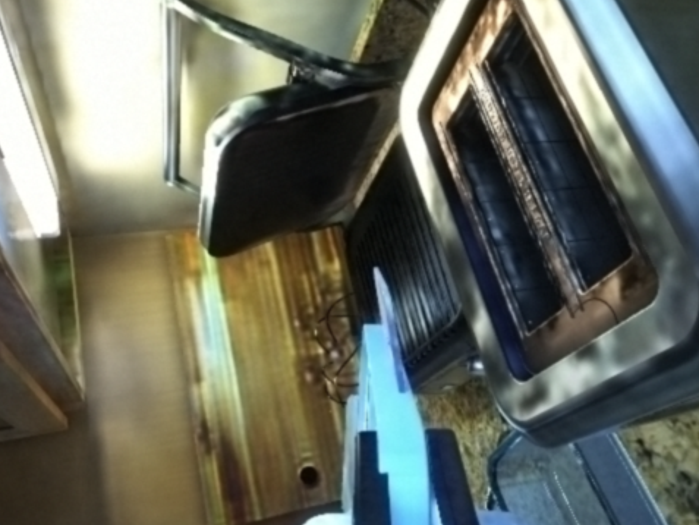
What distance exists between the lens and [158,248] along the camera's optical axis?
41.46 inches

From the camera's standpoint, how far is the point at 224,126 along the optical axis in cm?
58.3

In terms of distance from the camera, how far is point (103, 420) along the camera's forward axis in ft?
3.004

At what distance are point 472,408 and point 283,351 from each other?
0.364 metres

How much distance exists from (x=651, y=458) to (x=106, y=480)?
74.9 cm

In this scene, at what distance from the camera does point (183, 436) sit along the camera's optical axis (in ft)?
3.072

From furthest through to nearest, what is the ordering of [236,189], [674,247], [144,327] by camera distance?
[144,327] → [236,189] → [674,247]

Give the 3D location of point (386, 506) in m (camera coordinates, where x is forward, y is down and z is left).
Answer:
(0.121, 0.051, -0.008)

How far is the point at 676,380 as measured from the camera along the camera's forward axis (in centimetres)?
22.5

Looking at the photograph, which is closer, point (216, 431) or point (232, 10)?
point (232, 10)

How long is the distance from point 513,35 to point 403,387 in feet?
0.783

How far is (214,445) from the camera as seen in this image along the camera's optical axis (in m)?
0.917

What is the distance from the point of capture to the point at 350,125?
67.8 cm

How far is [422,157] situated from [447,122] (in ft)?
0.092

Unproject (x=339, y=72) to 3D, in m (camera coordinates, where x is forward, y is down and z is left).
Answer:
(0.609, -0.189, 0.010)

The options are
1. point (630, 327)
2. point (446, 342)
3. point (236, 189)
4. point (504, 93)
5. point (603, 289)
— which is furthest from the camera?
point (236, 189)

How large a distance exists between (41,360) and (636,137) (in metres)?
0.641

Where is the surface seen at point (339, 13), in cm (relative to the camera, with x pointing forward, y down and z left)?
(69.4, -28.0, 1.1)

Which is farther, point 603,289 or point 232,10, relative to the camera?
point 232,10

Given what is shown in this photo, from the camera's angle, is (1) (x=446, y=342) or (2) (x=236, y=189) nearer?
(1) (x=446, y=342)

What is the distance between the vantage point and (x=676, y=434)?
18.04 inches

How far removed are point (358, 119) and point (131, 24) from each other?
0.837ft

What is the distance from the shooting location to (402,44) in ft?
2.404
